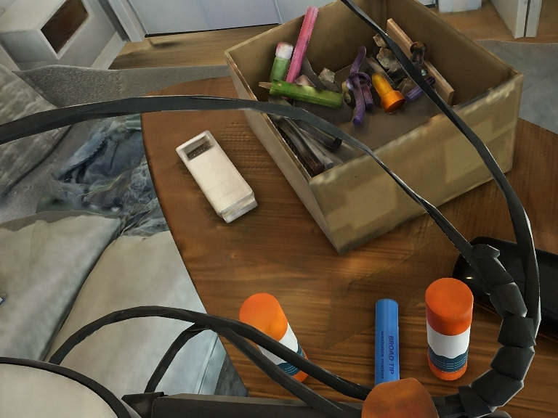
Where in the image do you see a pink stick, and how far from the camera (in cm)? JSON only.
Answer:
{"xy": [306, 28], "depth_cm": 53.5}

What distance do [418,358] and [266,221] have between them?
0.204m

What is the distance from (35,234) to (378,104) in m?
0.756

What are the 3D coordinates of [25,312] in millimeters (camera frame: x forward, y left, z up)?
(859, 436, -178)

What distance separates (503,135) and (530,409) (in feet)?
0.746

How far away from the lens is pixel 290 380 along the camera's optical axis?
18.5 cm

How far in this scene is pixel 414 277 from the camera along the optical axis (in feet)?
1.426

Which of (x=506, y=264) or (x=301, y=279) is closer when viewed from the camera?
(x=506, y=264)

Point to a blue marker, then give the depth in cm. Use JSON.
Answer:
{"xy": [382, 346], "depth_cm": 38.4}

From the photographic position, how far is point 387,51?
1.851 feet

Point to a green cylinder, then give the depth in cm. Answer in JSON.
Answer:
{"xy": [285, 91], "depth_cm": 51.4}

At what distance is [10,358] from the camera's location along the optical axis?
0.110m

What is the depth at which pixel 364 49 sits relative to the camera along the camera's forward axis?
1.895 ft

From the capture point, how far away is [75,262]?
0.961m

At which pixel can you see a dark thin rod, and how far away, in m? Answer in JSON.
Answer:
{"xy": [312, 162], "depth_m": 0.418}

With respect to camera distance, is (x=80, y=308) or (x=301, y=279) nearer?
(x=301, y=279)

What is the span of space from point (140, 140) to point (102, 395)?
1358 mm

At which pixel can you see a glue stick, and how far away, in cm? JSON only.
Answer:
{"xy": [445, 363], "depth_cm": 35.0}

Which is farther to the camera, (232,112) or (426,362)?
(232,112)

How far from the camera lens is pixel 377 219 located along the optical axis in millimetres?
453

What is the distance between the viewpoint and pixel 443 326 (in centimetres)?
30.6

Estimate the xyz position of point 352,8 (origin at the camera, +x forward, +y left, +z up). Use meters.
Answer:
(0.181, -0.027, 0.073)
